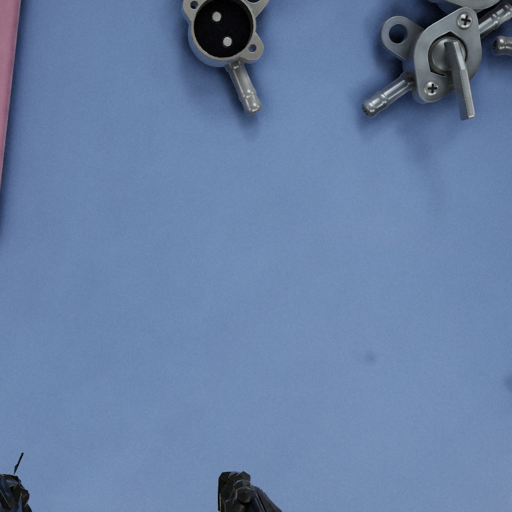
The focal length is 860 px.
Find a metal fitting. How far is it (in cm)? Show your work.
Pixel: (226, 30)
Opposite edges: (190, 47), (262, 53)
Span in pixels = √((262 - 190)² + (53 - 47)²) = 72 px
True span ≈ 2.4 cm
Depth = focal length × true span / span in pixels = 860 × 2.4 / 72 = 28.7 cm
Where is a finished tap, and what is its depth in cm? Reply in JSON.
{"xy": [446, 51], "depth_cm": 27.0}
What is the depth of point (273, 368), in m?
0.305
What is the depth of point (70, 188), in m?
0.293
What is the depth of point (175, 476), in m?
0.311
